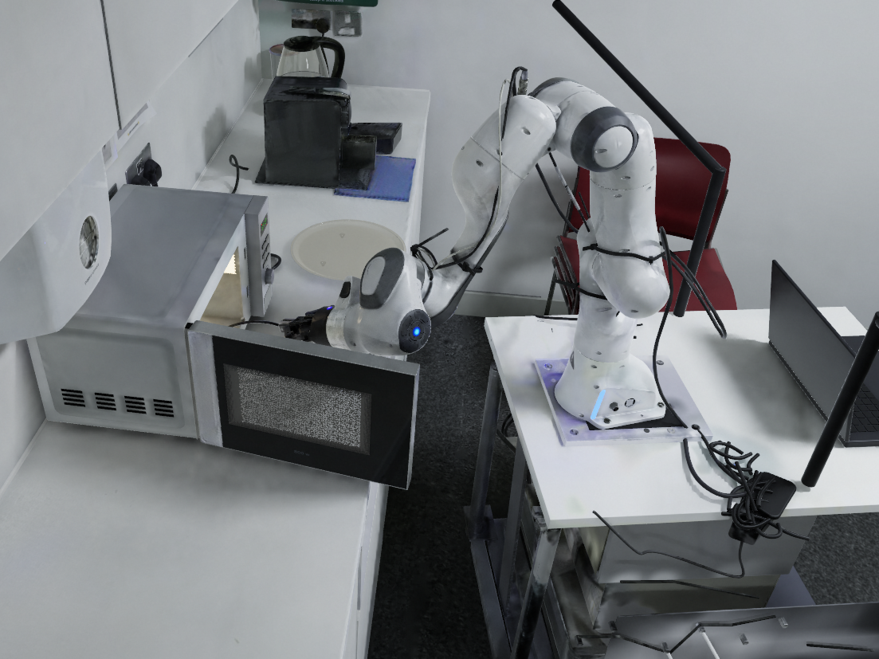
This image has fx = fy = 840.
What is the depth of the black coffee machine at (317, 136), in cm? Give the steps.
True span ≈ 29.4 cm
Edges: (314, 187), (322, 75)
Span in pixels = √((322 − 314)² + (187 − 75)²) = 112 px
Distance = focal length × true span / span in pixels = 840 × 29.4 / 112 = 220.5 cm
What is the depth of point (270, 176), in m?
2.200
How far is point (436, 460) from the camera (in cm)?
262.9
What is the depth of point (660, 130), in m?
2.783
